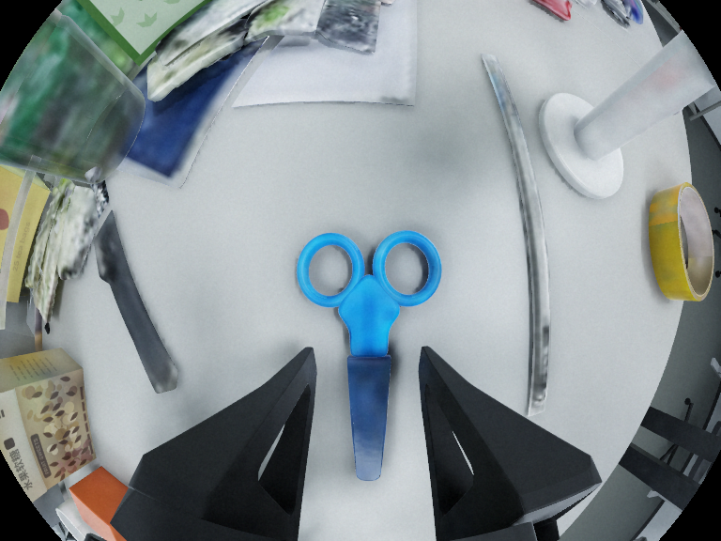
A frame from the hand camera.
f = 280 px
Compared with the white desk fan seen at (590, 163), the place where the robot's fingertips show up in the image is lower.
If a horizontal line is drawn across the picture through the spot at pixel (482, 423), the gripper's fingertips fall above it.
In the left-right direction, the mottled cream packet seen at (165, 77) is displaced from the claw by 12.0 centimeters to the left.
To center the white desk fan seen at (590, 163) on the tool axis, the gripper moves 13.2 centimeters to the right and 8.4 centimeters up.
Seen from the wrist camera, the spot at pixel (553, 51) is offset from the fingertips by 14.1 centimeters to the right.
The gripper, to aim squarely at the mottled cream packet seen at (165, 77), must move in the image up.
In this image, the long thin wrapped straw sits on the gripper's right.
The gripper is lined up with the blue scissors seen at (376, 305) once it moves 0.4 centimeters to the right and 1.3 centimeters up.
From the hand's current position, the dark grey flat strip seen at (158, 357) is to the left.
